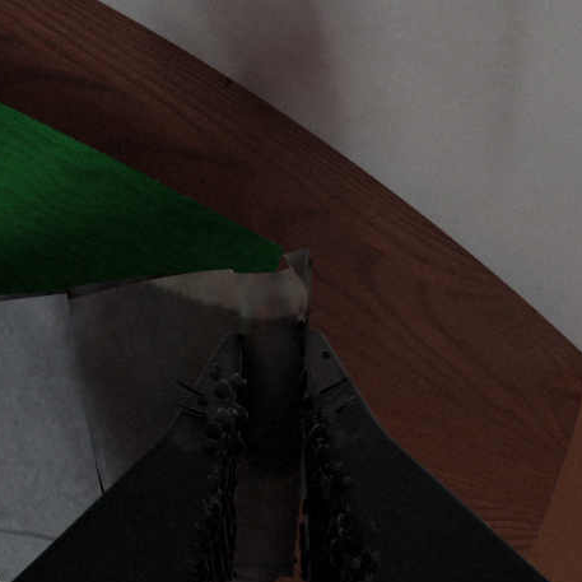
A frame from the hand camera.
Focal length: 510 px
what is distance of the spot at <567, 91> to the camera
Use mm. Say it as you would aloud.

two hundred fifty-eight millimetres

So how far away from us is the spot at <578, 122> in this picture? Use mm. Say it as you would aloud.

two hundred seventy-eight millimetres

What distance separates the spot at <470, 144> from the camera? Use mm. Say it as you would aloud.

three hundred fifty-one millimetres

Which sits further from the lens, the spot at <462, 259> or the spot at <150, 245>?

the spot at <462, 259>

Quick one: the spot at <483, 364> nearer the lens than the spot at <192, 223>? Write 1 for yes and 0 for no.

0

